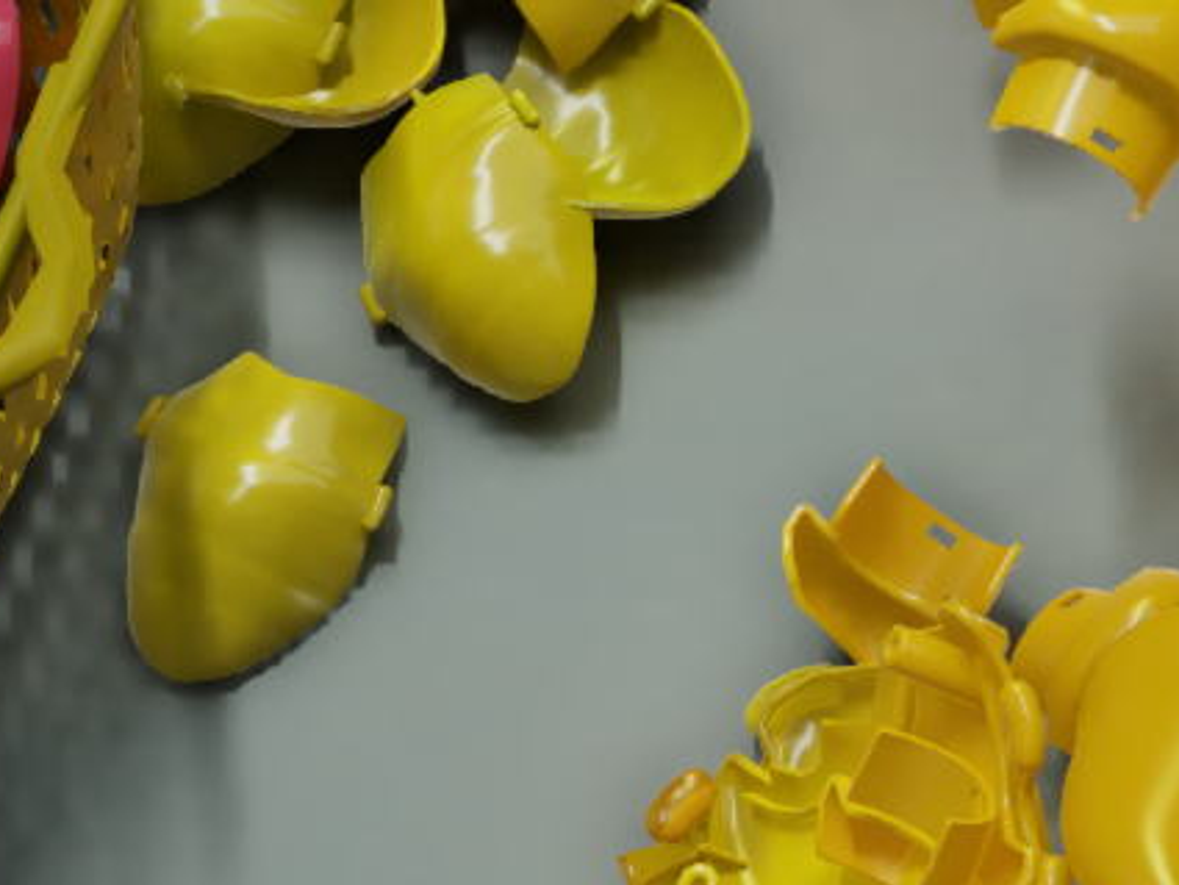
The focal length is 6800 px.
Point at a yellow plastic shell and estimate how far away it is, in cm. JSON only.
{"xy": [459, 156], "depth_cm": 91.5}
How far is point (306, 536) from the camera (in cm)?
91.8
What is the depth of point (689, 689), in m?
0.902
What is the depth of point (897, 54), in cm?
92.8
